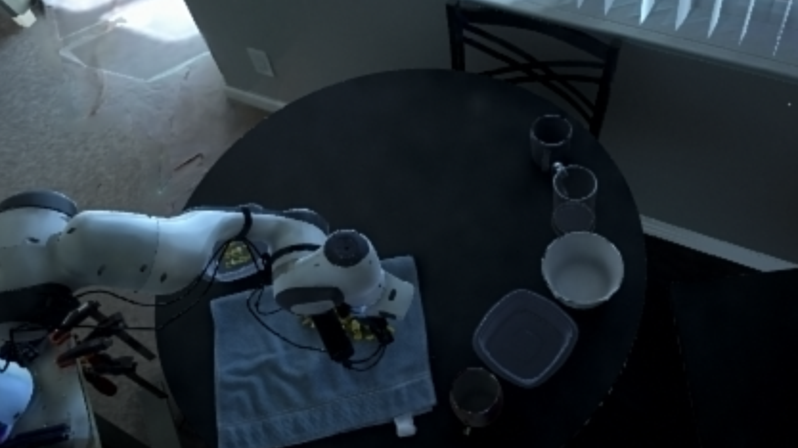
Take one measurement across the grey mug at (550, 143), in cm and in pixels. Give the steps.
True size ≈ 8.2 cm
Opposite edges: (532, 143), (570, 143)
Size in pixels = 570 - 532 = 38 px
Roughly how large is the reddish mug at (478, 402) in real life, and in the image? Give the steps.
True size ≈ 10.2 cm
Opposite edges: (466, 369), (487, 424)
Size in pixels = √((487 - 466)² + (424 - 369)²) = 59 px
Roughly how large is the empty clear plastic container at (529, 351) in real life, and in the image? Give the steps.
True size ≈ 18.1 cm
Opposite edges: (492, 371), (558, 304)
Size in pixels = √((558 - 492)² + (371 - 304)²) = 94 px
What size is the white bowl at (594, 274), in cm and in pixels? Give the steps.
True size ≈ 15.5 cm
Opposite edges: (554, 241), (610, 296)
Size in pixels = √((610 - 554)² + (296 - 241)²) = 78 px
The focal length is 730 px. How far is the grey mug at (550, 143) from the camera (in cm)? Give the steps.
Depth = focal length × true size / size in pixels = 730 × 8.2 / 38 = 157.5 cm
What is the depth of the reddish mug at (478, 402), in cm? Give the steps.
Depth = focal length × true size / size in pixels = 730 × 10.2 / 59 = 126.2 cm
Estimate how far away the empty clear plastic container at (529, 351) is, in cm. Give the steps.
Depth = focal length × true size / size in pixels = 730 × 18.1 / 94 = 140.6 cm
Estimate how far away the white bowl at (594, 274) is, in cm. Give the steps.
Depth = focal length × true size / size in pixels = 730 × 15.5 / 78 = 145.1 cm
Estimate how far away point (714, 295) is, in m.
1.802
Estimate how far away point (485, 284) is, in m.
1.518
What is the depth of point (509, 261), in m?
1.545
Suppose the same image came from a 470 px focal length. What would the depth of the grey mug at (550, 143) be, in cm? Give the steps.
Depth = focal length × true size / size in pixels = 470 × 8.2 / 38 = 101.4 cm
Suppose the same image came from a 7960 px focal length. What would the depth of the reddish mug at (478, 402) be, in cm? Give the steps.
Depth = focal length × true size / size in pixels = 7960 × 10.2 / 59 = 1376.1 cm
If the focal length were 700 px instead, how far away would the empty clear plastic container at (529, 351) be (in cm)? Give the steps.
Depth = focal length × true size / size in pixels = 700 × 18.1 / 94 = 134.8 cm
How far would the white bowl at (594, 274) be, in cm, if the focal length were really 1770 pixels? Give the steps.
Depth = focal length × true size / size in pixels = 1770 × 15.5 / 78 = 351.7 cm
